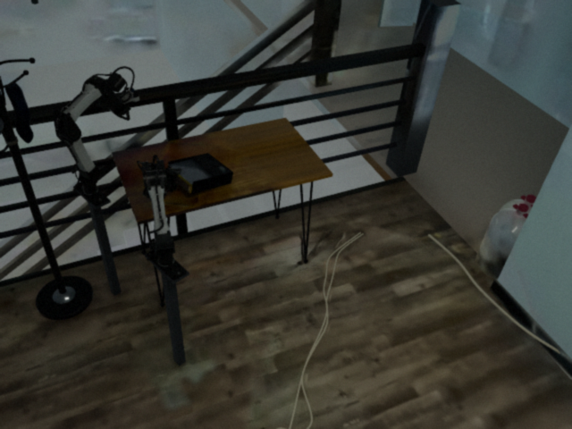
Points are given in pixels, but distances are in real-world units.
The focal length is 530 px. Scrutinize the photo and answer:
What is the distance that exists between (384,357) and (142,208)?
4.847 feet

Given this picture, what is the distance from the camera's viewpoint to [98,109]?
2731 mm

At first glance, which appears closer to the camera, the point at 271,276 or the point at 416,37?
the point at 271,276

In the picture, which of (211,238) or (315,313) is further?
(211,238)

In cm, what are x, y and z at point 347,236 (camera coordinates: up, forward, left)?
(-14.5, 352.7, -40.5)

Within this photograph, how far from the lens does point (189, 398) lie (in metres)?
2.613

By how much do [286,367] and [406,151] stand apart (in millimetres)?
1896

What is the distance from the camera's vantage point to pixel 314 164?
112.68 inches

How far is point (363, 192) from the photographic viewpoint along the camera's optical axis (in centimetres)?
388.0

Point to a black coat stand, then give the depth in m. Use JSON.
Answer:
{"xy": [70, 300], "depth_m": 2.976}

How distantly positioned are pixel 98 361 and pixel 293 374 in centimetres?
100.2

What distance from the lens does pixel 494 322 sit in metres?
3.060

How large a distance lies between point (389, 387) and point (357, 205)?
1420mm

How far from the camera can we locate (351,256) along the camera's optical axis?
3.394 meters

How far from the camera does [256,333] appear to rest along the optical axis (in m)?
2.914

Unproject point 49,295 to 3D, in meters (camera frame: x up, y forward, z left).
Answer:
(-0.455, 2.997, 1.329)

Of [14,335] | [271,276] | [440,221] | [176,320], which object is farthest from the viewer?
[440,221]

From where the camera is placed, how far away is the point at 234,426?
8.256 ft

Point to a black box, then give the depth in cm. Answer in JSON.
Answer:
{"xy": [203, 168], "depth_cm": 264.8}
